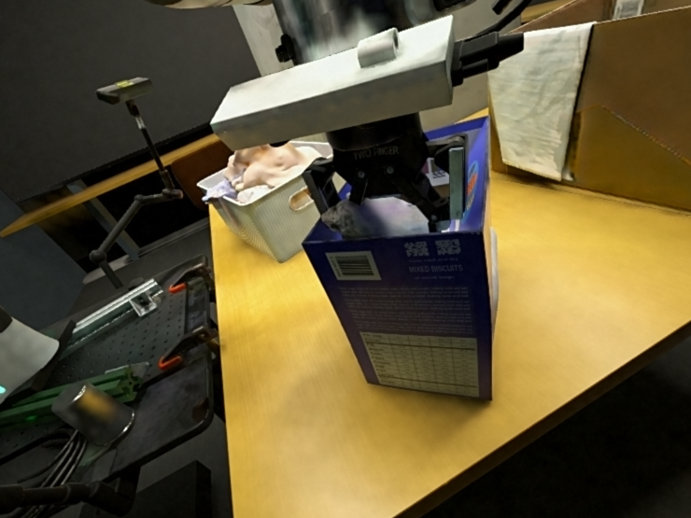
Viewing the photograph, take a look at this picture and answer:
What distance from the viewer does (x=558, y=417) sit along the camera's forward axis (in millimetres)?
337

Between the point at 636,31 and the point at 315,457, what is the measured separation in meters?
0.681

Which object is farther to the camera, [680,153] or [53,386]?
[53,386]

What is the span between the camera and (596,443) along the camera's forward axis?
0.872 metres

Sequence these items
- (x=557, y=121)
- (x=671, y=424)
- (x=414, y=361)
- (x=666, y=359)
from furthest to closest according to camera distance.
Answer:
1. (x=666, y=359)
2. (x=671, y=424)
3. (x=557, y=121)
4. (x=414, y=361)

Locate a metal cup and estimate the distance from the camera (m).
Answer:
(77, 400), 0.455 m

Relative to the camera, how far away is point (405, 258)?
10.67 inches

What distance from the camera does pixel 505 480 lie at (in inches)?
34.37

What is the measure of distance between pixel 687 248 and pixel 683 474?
0.753m

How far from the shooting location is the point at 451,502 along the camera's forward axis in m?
0.873

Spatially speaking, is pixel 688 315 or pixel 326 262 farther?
pixel 688 315

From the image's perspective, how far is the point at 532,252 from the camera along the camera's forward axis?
1.726 ft

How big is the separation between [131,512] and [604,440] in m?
1.472

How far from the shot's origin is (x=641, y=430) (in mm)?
862

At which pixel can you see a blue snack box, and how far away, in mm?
(439, 314), 300 mm

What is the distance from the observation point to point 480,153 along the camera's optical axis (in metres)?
0.357

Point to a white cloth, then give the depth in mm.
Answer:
[542, 128], 600 mm

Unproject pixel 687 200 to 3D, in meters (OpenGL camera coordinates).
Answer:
(0.505, 0.084, -0.471)

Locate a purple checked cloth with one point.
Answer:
(214,194)

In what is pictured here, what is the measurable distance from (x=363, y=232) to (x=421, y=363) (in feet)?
0.563

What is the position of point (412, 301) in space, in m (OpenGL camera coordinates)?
(0.064, -0.042, -0.302)
